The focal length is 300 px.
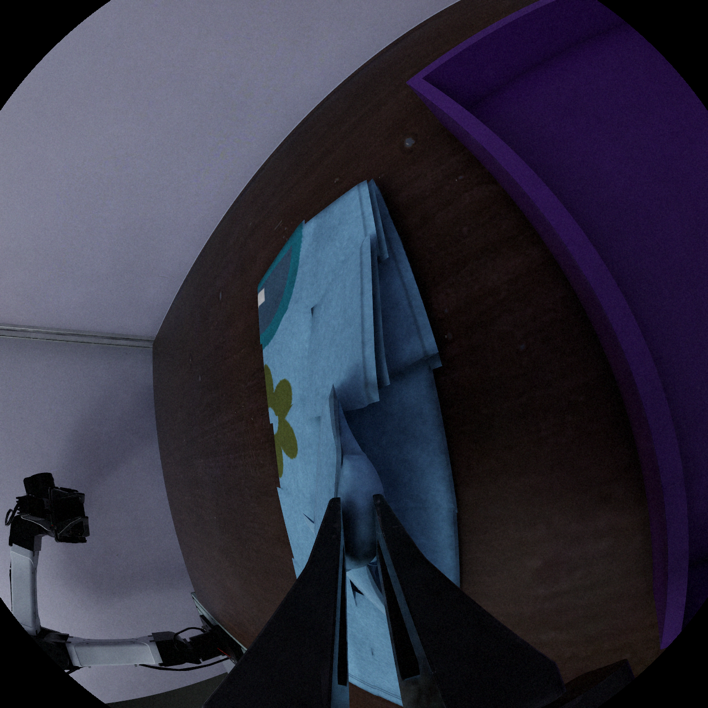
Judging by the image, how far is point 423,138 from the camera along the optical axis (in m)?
0.157

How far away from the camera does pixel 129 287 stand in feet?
1.626

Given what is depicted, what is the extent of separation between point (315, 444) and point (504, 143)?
182 mm

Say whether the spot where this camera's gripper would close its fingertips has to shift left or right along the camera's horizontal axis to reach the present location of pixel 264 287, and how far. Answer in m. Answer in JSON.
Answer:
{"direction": "left", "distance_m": 0.081}

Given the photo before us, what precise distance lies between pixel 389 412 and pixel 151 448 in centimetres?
77.6

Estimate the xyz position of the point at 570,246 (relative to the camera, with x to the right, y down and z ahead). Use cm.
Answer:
(6.7, -3.3, 7.1)

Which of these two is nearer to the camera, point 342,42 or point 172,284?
point 342,42

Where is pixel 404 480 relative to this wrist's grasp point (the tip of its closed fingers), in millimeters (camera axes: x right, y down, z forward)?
(26, 17, 58)

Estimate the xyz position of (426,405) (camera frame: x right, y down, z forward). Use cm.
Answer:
(3.6, 2.6, 14.5)

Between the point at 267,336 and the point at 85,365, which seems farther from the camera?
the point at 85,365

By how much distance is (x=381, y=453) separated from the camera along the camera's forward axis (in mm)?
161

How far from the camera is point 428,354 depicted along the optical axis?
5.57 inches

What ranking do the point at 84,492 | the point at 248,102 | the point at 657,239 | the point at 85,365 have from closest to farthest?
the point at 657,239, the point at 248,102, the point at 84,492, the point at 85,365

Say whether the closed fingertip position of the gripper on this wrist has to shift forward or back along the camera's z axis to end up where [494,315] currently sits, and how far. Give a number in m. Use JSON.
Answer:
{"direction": "forward", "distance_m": 0.037}

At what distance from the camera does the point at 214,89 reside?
21.4cm

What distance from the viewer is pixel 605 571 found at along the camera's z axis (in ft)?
0.243

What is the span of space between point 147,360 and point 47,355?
1.036 feet

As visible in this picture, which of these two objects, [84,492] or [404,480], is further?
[84,492]

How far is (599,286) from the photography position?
6.5 centimetres

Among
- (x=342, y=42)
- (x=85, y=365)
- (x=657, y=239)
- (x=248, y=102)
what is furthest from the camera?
(x=85, y=365)

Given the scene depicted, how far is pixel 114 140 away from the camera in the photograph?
0.700 feet

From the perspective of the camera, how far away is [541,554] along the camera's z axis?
0.324 ft

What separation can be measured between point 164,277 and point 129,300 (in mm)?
130

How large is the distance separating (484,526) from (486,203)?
166mm

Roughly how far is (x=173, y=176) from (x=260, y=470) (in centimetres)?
40.0

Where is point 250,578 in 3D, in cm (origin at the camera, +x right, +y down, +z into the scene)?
(-13.0, 28.3, 28.1)

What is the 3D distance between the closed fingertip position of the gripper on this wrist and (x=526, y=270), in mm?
124
